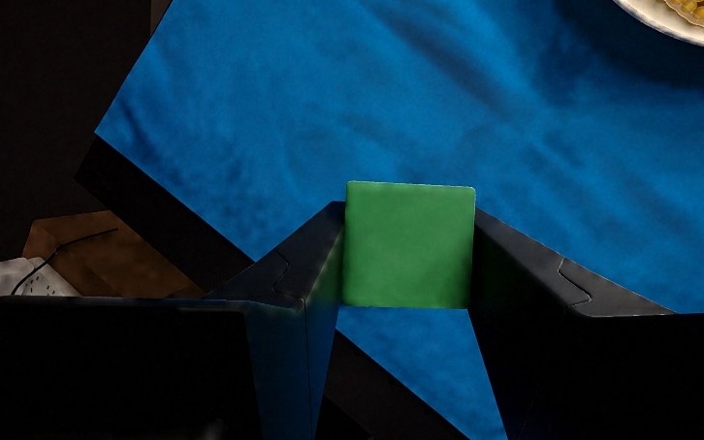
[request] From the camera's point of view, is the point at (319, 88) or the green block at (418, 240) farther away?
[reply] It's the point at (319, 88).
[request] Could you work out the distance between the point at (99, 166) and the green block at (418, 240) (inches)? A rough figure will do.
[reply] They're about 12 in apart.
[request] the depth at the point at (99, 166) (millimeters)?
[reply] The point at (99, 166) sits about 309 mm away.
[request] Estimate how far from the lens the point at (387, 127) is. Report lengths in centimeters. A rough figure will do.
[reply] 26 cm, roughly.
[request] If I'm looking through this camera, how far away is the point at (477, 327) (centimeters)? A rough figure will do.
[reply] Around 9 cm.
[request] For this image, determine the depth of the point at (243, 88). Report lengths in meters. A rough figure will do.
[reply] Estimated at 0.27 m.
